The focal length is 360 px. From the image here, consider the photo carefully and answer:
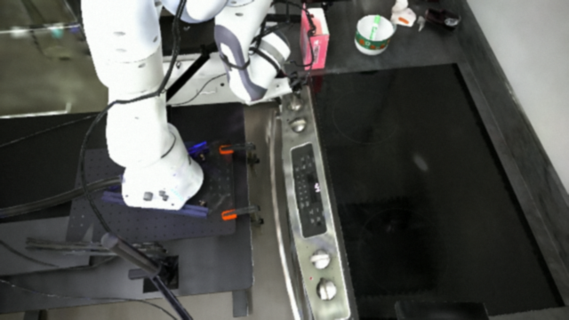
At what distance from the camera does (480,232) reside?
98.2 cm

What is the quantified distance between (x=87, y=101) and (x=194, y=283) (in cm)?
116.3

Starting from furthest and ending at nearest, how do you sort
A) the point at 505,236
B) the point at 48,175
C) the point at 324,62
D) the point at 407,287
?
the point at 324,62, the point at 48,175, the point at 505,236, the point at 407,287

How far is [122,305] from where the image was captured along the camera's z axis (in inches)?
69.05

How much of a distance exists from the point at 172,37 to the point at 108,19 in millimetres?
1362

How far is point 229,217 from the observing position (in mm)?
1015

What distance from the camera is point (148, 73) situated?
60.3cm

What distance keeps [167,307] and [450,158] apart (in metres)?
1.436

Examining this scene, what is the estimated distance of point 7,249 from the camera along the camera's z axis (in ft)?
3.202

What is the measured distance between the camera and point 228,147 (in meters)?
1.103

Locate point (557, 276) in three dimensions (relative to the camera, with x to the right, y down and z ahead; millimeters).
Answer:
(702, 298, 936)

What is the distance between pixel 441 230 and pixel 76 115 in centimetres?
117.2

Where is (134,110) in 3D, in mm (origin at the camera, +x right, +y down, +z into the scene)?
(-280, -92, 682)

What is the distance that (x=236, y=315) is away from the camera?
1668 millimetres

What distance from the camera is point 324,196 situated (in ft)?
3.381

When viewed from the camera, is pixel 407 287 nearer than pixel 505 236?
Yes

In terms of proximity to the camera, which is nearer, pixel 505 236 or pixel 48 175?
pixel 505 236

